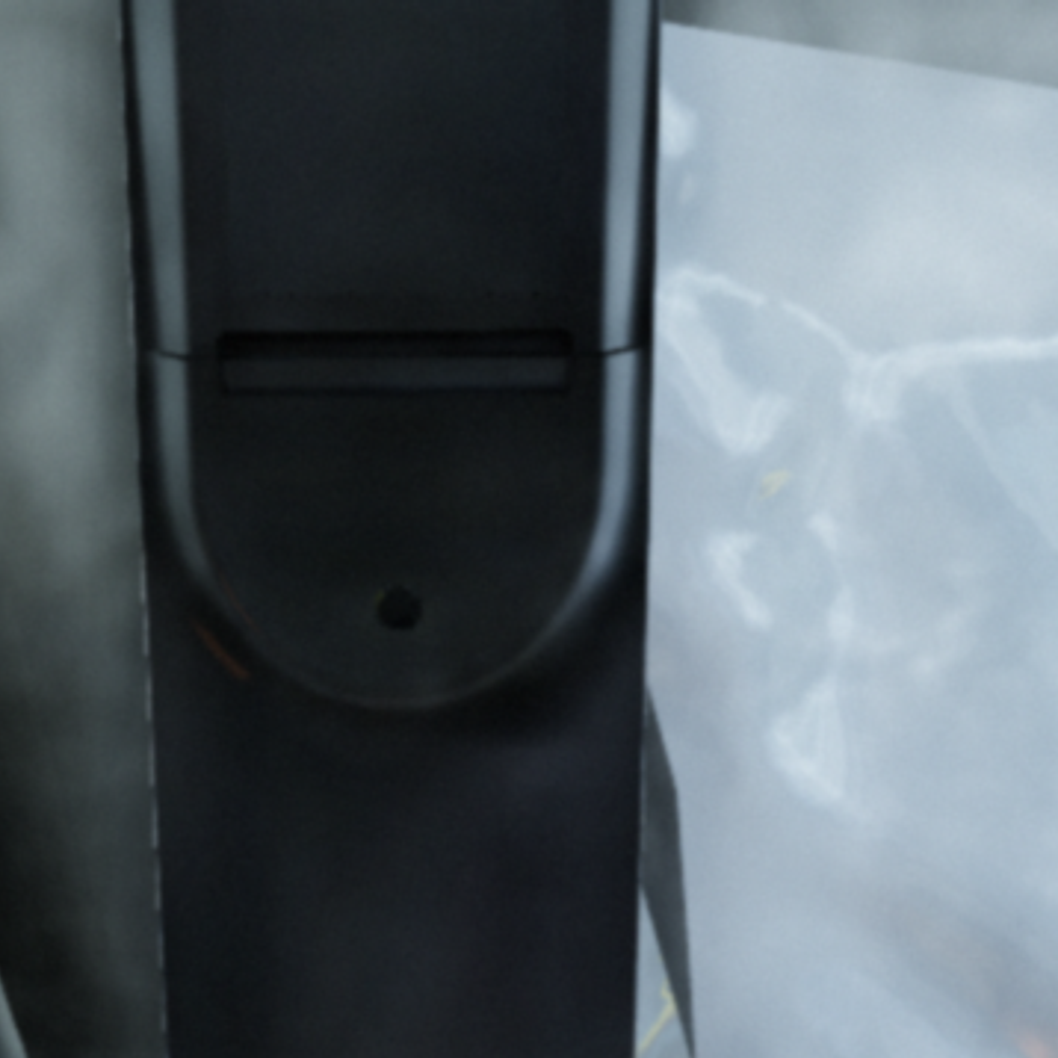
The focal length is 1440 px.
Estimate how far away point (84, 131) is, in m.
0.149
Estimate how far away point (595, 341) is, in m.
0.125
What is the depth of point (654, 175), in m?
0.132
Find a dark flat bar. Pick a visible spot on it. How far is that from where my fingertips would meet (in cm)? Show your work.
Where the fingertips would meet: pixel (604, 875), depth ≈ 7.7 cm
Dark flat bar: pixel (299, 666), depth ≈ 13.1 cm
Forward = object depth - fingertip depth = 13.1 - 7.7 = 5.4 cm
Right of the fingertips ≈ -2.0 cm
Down from the fingertips ≈ -0.6 cm
Distance = √(forward² + right² + down²) = √(5.4² + (-2.0)² + (-0.6)²) = 5.8 cm
